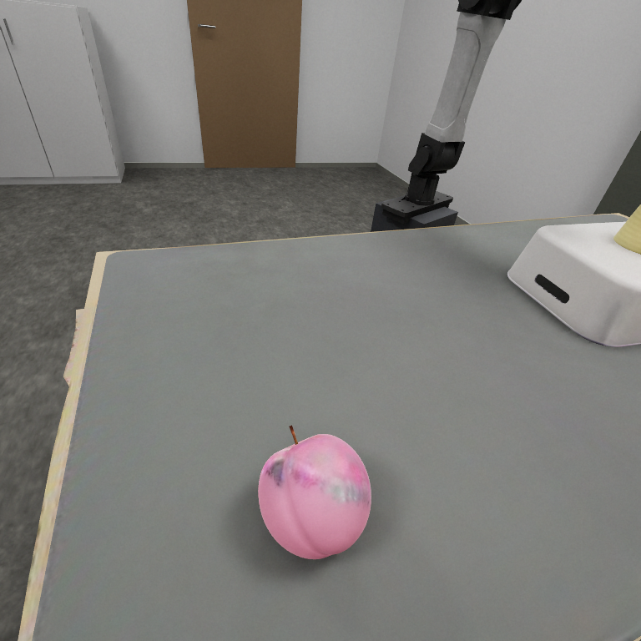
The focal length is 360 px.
Input: How far does the pink peach at (297, 491) lie from the point of view of this shot (cm)? Tell me briefly.
Output: Somewhere near 22.1 centimeters.
Input: Now find how far the white plastic bin at (591, 262) is from the pink peach at (297, 491). (in cm) Tell me briefly.
Output: Looks like 49.3 centimeters.
Input: Checking: how far is the spot at (565, 404) from my camera right now (cm)? Tell me briefly.
Output: 39.5 centimeters.
Input: What's the camera's distance to the white plastic bin at (591, 262) (cm)? Answer in a sentence.
Output: I'd estimate 48.1 centimeters.
Input: I'd like the distance from the camera to the spot at (128, 493). (in cm) Tell me briefly.
Output: Maybe 28.1 centimeters.
Input: please estimate depth for the spot at (451, 563)
(in cm) Tell me briefly.
Output: Depth: 26.2 centimeters.
Input: Which is nearer to the camera, would you say: the spot at (532, 308) or the spot at (537, 436)? Answer in a sentence.
Output: I'd say the spot at (537, 436).
Input: camera to the spot at (386, 615) distance pls
(in cm) Answer in a sentence.
Output: I'd say 23.5 centimeters.
